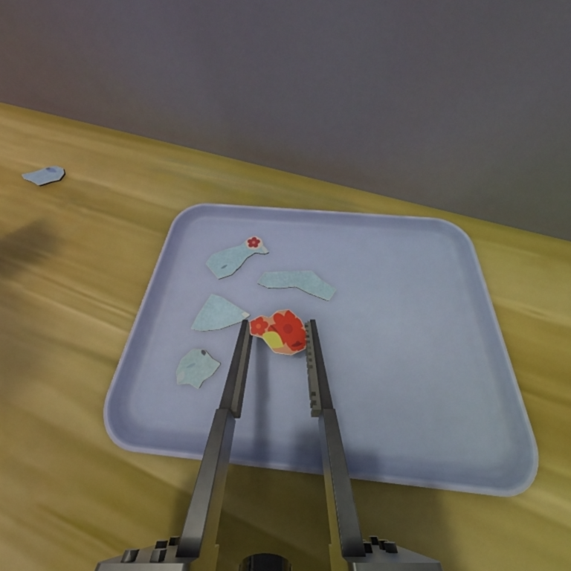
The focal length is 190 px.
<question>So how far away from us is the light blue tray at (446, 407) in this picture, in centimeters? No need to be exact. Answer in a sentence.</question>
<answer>In this image, the depth of the light blue tray at (446, 407) is roughly 14 cm.</answer>
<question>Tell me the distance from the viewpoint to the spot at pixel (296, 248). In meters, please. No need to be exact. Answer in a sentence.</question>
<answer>The spot at pixel (296, 248) lies at roughly 0.19 m from the camera.</answer>
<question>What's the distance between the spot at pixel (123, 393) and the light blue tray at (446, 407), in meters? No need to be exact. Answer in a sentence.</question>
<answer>The light blue tray at (446, 407) lies at a distance from the spot at pixel (123, 393) of about 0.24 m.</answer>
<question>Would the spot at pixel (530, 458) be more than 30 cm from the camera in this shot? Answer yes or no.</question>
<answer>No.</answer>
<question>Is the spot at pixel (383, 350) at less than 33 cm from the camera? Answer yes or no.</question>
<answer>Yes.</answer>
